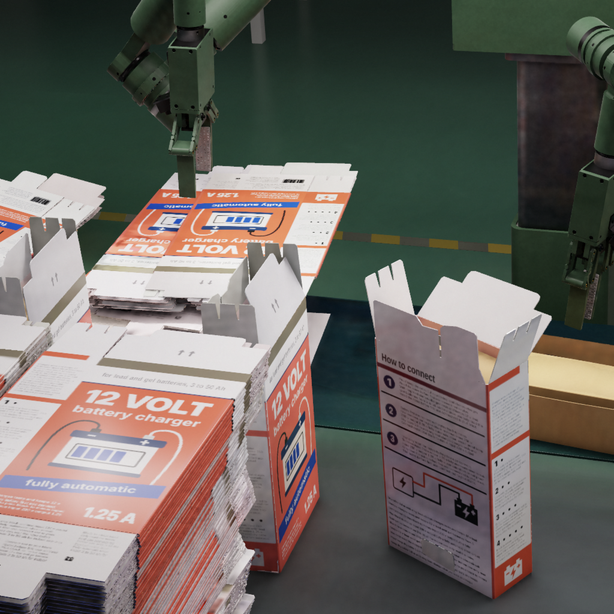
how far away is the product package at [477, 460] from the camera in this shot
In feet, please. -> 6.0ft.
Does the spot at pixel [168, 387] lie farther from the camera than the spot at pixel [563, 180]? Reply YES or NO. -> NO.
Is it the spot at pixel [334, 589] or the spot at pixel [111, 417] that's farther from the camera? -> The spot at pixel [334, 589].
